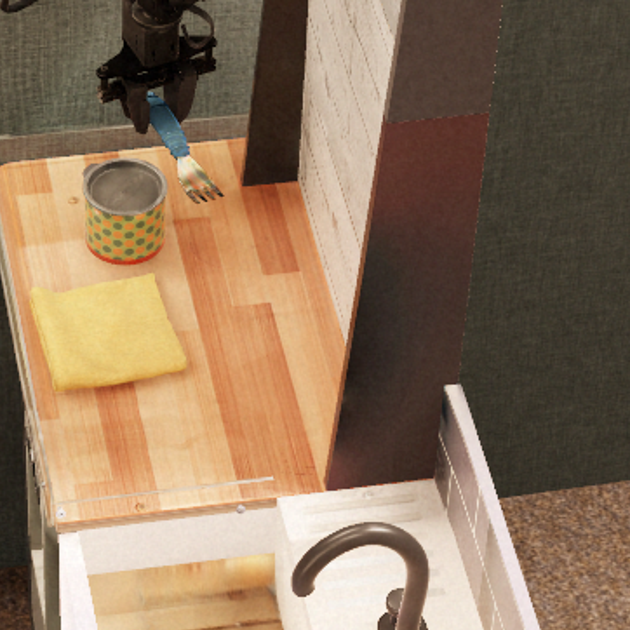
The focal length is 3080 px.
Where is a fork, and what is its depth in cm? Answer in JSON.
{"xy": [160, 113], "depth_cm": 240.5}
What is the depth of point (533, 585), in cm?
288.4
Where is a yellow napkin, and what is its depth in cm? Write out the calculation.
Pixel: (119, 315)
Endpoints: (40, 340), (170, 324)
Size in the image = √((170 - 40)² + (340 - 324)²) = 131 px
Actual size ≈ 10.1 cm
Distance from the camera = focal length × actual size / size in the image = 3080 × 10.1 / 131 = 237.5 cm
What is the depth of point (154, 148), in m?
2.503
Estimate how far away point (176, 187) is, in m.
2.472
